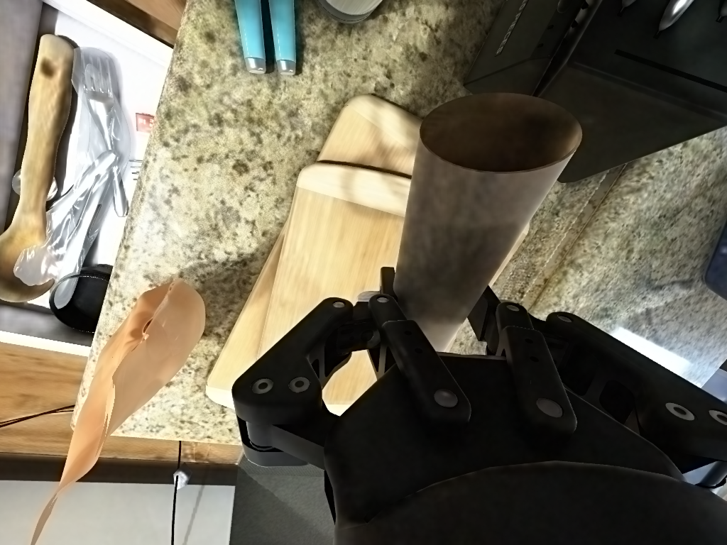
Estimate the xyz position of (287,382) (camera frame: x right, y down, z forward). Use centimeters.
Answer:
(-2.1, 3.0, 8.0)

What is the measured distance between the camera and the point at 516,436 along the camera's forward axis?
7.1 centimetres

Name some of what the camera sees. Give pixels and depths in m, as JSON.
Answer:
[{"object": "teal kitchen utensil", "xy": [255, 35], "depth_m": 0.256}, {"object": "plastic wrapped utensils", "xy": [97, 70], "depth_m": 0.335}, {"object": "tan curved sheet", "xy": [144, 360], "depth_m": 0.220}, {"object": "brown cardboard container", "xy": [488, 208], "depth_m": 0.076}, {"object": "wooden spoon", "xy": [58, 63], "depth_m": 0.320}]

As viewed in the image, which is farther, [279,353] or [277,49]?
[277,49]

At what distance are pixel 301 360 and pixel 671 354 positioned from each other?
68.7 centimetres

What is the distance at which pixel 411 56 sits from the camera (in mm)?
316

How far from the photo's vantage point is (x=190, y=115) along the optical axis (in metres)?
0.281

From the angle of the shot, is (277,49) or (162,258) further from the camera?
(162,258)

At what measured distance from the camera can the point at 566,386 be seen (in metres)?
0.114

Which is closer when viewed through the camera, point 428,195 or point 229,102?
point 428,195

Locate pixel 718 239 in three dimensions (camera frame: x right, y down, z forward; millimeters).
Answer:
(488, -45, 400)

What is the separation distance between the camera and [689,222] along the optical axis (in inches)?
14.84

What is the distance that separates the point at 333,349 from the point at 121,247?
0.313m

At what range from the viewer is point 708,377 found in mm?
572

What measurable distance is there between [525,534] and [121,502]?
184.5 centimetres

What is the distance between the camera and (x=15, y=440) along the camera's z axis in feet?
3.912

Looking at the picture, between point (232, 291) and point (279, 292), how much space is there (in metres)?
0.065

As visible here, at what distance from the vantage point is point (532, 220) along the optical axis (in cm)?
44.7
